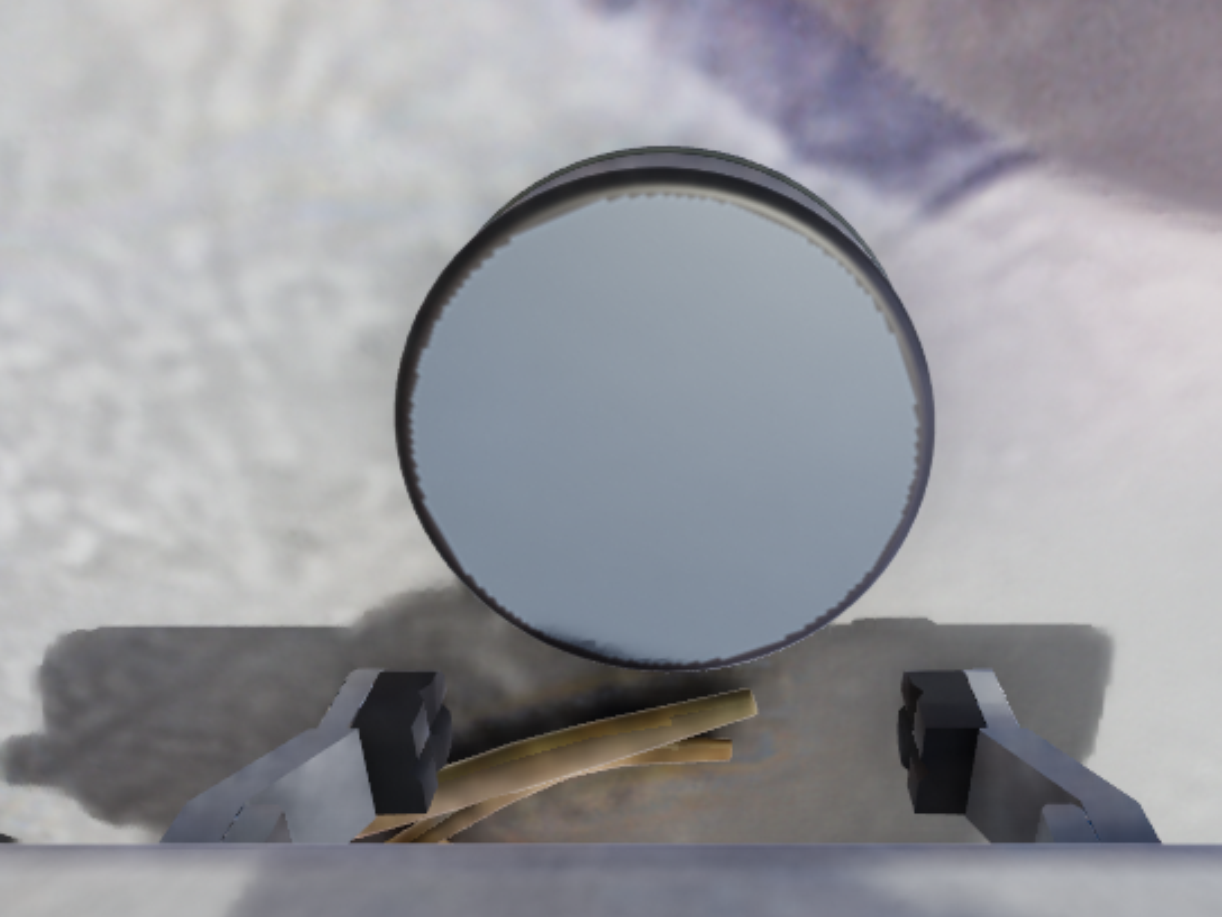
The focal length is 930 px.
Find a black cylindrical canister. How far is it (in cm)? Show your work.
Position in the image: (623, 313)
Endpoints: (480, 228), (854, 602)
Apparent span = √((854 - 480)² + (602 - 228)²) = 529 px
True span ≈ 7.9 cm
Distance = focal length × true span / apparent span = 930 × 7.9 / 529 = 13.9 cm
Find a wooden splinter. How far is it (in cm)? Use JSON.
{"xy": [475, 790], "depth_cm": 18.7}
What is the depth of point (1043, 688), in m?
0.187
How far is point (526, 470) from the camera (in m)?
0.139
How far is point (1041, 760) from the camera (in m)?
0.134
